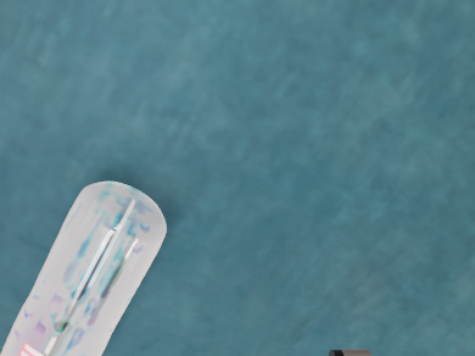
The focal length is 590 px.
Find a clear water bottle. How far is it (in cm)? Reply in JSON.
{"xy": [104, 273], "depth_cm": 29.7}
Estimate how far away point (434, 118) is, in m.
0.324
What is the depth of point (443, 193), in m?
0.345
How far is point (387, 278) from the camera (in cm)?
37.1
